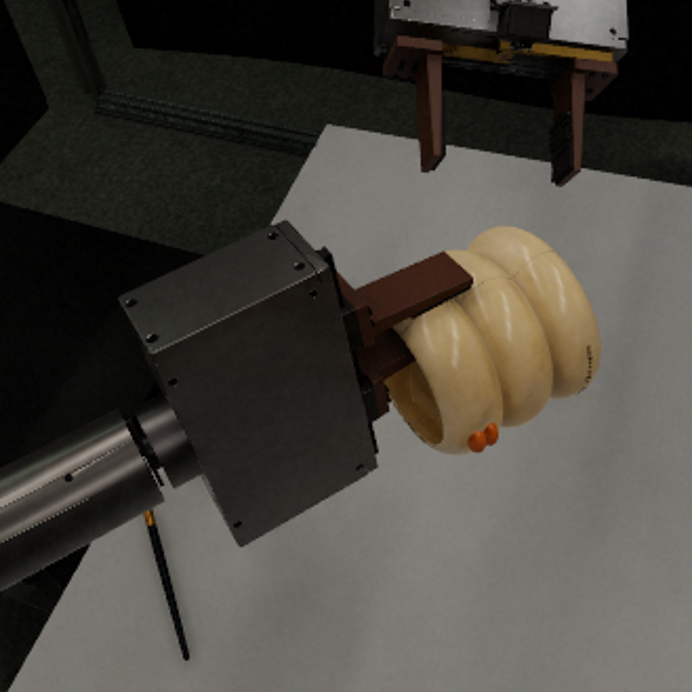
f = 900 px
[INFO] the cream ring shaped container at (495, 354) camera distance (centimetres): 44.7
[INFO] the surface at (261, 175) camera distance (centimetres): 185.9
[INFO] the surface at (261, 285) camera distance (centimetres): 37.7
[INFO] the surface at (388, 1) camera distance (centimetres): 49.3
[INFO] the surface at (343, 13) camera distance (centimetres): 189.5
